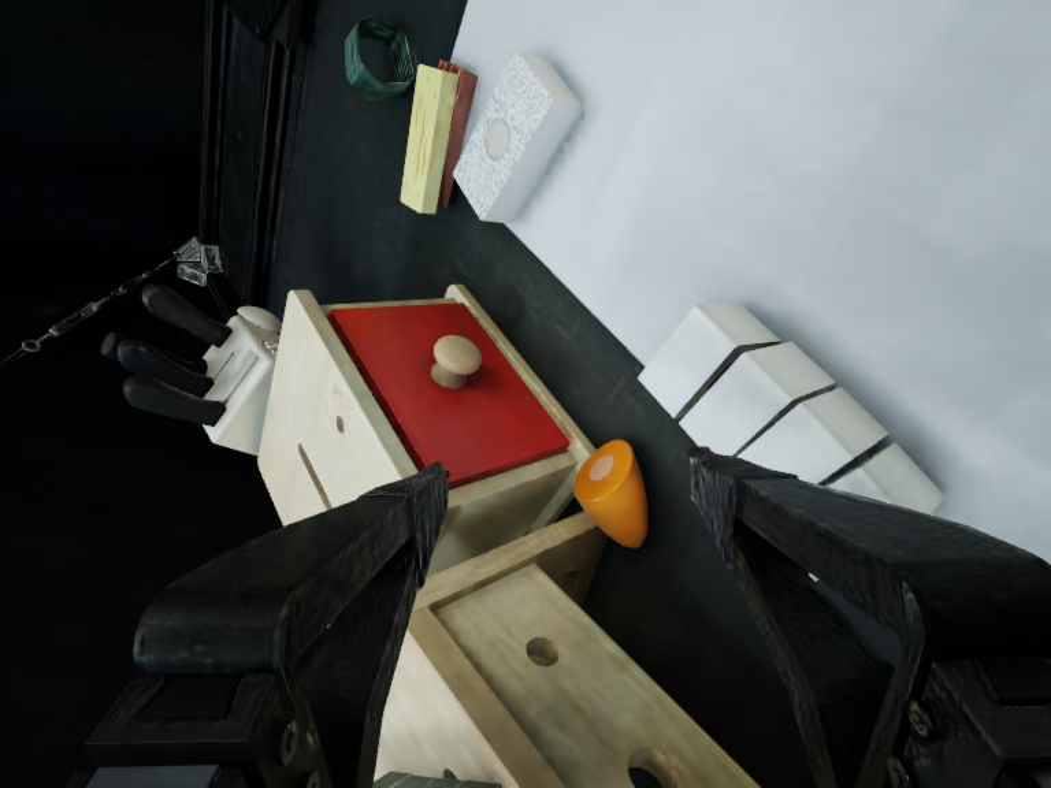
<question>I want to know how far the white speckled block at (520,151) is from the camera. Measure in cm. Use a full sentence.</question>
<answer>The white speckled block at (520,151) has a depth from the camera of 25.8 cm.</answer>
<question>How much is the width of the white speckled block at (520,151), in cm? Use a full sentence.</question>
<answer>The white speckled block at (520,151) is approximately 4.4 cm in width.</answer>
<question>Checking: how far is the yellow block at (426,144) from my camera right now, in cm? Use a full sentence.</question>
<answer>The camera sees the yellow block at (426,144) at a depth of 31.0 cm.</answer>
